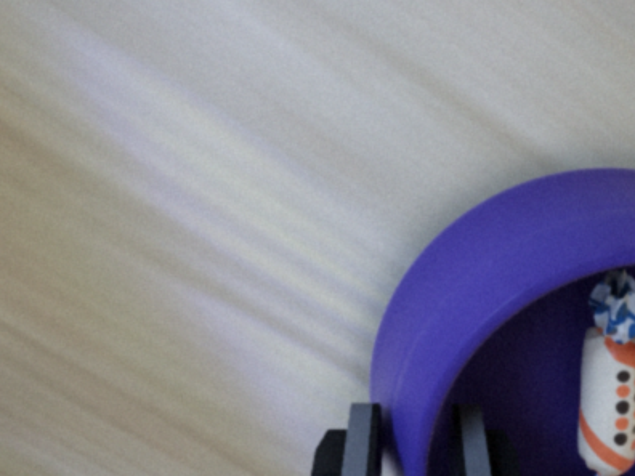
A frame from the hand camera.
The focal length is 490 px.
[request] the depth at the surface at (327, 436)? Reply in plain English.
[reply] Somewhere near 11.4 cm.
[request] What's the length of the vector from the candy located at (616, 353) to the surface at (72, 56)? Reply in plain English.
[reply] About 15.4 cm.
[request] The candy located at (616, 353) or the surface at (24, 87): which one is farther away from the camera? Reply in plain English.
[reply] That would be the surface at (24, 87).
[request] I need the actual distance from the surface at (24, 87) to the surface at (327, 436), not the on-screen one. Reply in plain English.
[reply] 11.7 cm or so.
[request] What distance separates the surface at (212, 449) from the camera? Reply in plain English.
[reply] Roughly 16.0 cm from the viewpoint.
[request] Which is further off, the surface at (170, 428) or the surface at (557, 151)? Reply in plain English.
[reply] I'd go with the surface at (170, 428).
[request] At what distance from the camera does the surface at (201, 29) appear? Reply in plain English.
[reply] Depth: 13.0 cm.
